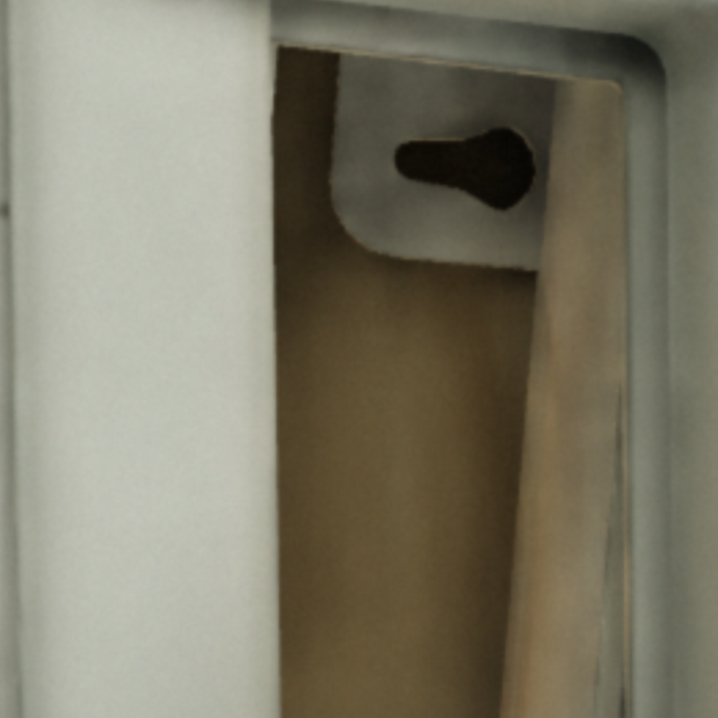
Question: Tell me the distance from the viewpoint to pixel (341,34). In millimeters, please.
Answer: approx. 123 millimeters

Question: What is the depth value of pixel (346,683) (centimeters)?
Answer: approx. 17.0 centimeters

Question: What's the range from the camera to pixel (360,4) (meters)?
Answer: approx. 0.123 meters

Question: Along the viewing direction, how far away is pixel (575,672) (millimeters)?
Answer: approx. 136 millimeters

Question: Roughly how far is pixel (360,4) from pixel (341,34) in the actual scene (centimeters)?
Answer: approx. 0.2 centimeters

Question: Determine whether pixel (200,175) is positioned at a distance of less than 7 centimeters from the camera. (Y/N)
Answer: N

